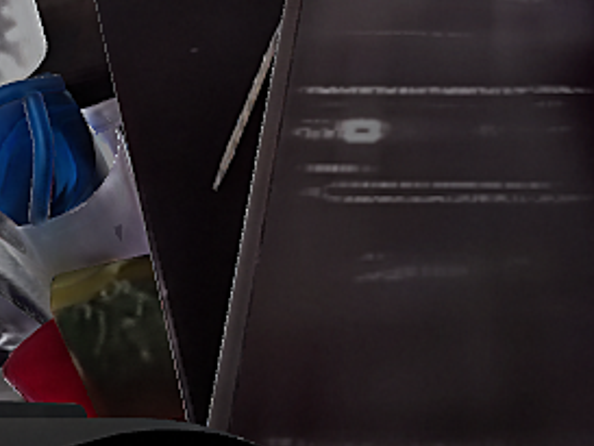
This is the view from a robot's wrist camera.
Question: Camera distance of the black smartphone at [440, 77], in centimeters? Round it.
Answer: 16 centimeters

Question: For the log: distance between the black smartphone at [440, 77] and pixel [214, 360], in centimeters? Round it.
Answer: 8 centimeters

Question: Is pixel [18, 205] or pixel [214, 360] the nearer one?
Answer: Pixel [214, 360]

